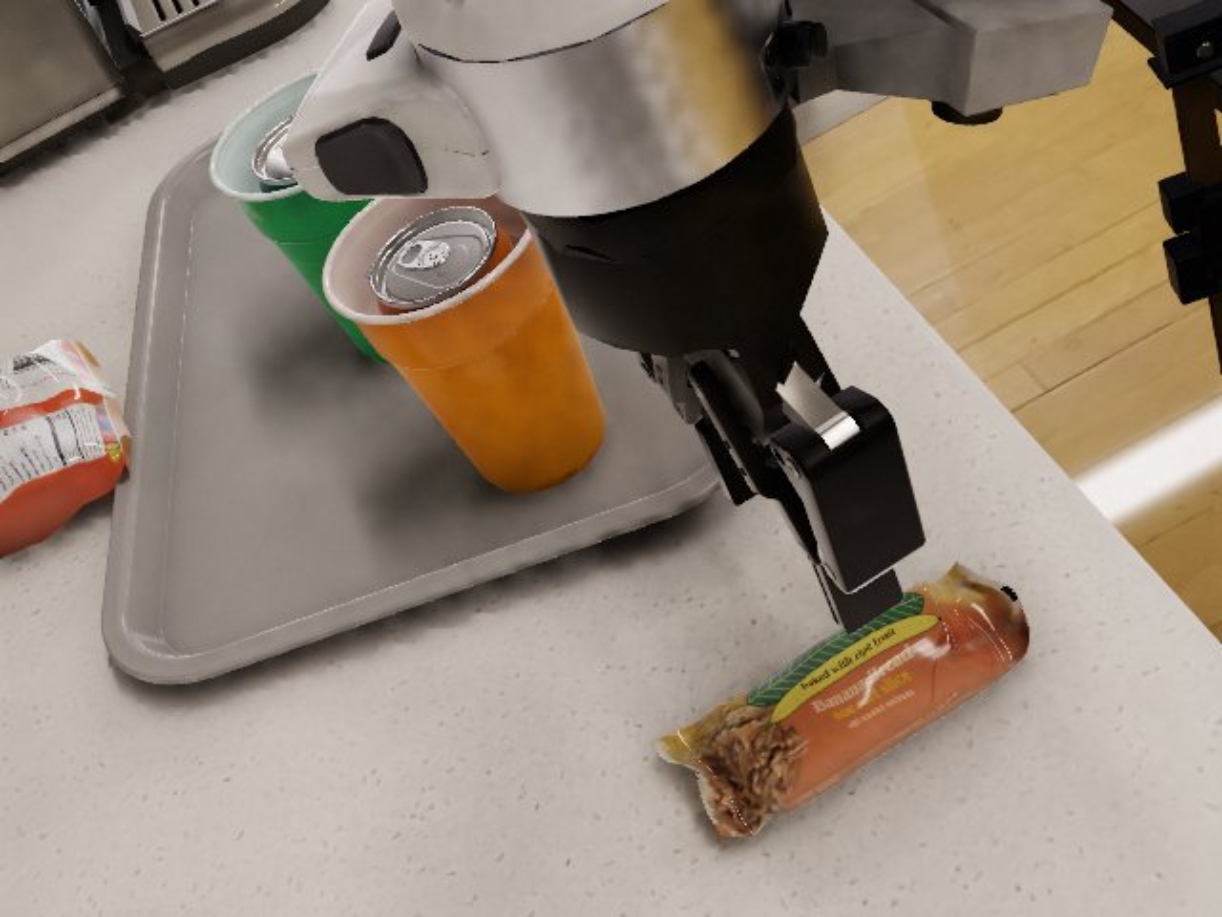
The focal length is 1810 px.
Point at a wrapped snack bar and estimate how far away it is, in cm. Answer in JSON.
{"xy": [953, 619], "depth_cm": 60.9}
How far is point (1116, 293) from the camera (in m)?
1.941
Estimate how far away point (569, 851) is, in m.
0.628
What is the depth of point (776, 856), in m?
0.597
